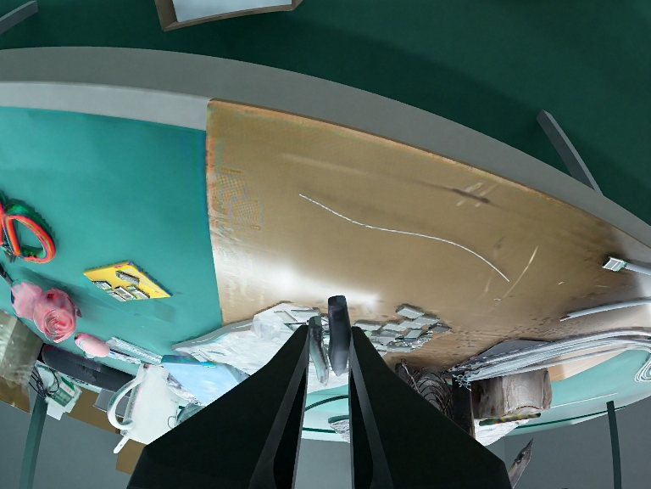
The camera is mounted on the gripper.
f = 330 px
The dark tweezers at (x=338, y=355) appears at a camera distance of 0.120 meters.
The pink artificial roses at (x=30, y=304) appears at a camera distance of 0.210 meters.
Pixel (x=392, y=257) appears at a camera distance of 0.150 meters.
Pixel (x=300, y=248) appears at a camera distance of 0.150 meters.
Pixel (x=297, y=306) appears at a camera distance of 0.194 meters.
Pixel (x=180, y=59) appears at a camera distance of 0.103 meters.
